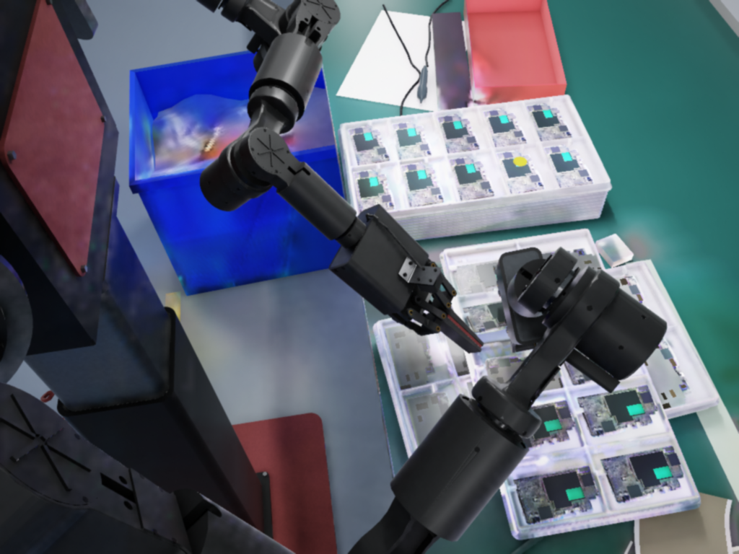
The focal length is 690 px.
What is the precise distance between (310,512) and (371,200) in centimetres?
83.8

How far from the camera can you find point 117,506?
351 mm

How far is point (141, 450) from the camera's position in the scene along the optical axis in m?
1.038

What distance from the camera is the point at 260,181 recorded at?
29.96 inches

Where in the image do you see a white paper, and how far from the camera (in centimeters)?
(368, 79), 135.4 centimeters

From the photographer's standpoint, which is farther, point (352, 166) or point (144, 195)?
point (144, 195)

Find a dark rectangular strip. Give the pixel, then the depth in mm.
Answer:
[452,49], 1375 mm

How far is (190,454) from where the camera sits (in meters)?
1.075

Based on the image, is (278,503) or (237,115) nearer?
(278,503)

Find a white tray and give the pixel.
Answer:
(594,451)

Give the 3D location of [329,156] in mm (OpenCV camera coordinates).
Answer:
(-97, -292, 1666)

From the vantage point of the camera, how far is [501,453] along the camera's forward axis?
52.9cm

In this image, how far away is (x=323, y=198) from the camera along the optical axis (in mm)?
764

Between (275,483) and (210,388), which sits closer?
(210,388)

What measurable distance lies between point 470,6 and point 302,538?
4.002ft

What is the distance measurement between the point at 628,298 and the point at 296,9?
637mm

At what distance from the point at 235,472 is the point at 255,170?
75.4cm

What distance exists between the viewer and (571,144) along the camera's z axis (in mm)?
1116

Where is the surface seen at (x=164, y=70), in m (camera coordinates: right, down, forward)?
(-0.561, -0.567, 1.882)

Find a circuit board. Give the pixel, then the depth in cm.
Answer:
(461, 132), 115.1 cm

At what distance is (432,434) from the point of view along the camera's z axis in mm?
557
